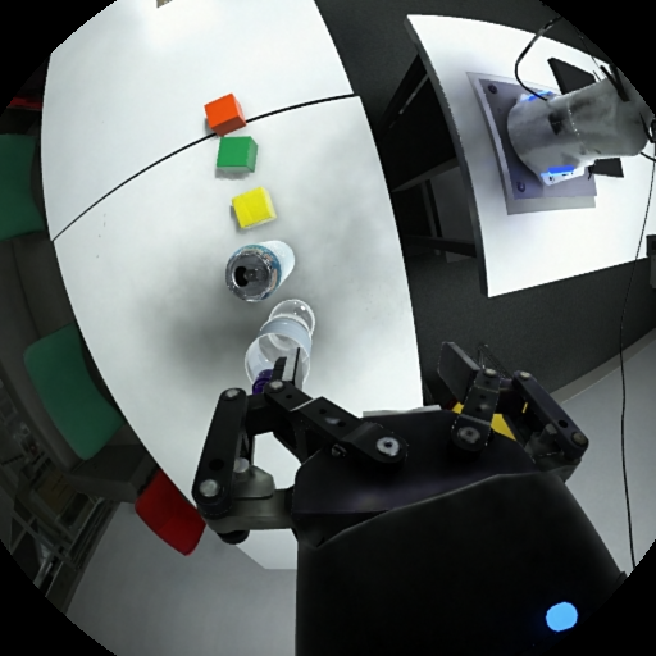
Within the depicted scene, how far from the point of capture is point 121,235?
0.399 m

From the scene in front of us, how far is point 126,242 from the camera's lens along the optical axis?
0.405m

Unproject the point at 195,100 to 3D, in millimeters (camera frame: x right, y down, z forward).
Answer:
(-239, -410, 318)

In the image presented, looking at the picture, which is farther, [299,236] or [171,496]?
[171,496]

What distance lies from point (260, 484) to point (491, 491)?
0.062 metres

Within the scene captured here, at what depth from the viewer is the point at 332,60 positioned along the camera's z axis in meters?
0.302

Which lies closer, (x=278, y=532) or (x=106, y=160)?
(x=106, y=160)

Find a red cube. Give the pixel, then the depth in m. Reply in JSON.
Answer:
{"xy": [231, 118], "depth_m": 0.301}

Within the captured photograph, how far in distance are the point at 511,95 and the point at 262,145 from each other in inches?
19.04

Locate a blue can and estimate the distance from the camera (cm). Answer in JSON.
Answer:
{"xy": [250, 267], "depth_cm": 27.4}

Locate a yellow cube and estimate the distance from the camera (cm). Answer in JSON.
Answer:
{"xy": [255, 209], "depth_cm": 35.5}

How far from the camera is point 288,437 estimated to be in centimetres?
10.8

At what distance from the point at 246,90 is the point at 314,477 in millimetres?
535

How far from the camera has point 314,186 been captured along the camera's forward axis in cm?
39.0

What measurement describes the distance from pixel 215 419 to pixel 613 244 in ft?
2.889

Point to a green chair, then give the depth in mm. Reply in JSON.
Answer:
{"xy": [85, 426], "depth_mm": 666}

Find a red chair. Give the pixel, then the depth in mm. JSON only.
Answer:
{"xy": [158, 506], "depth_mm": 826}

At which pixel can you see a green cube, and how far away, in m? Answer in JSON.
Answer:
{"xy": [244, 154], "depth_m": 0.324}

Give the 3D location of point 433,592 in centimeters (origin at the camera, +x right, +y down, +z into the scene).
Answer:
(1.4, 3.6, 2.2)

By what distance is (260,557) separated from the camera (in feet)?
2.735

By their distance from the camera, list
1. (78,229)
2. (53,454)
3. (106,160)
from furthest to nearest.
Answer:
(53,454) → (78,229) → (106,160)

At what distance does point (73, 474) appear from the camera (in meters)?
0.853

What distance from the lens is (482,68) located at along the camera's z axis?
0.278 meters
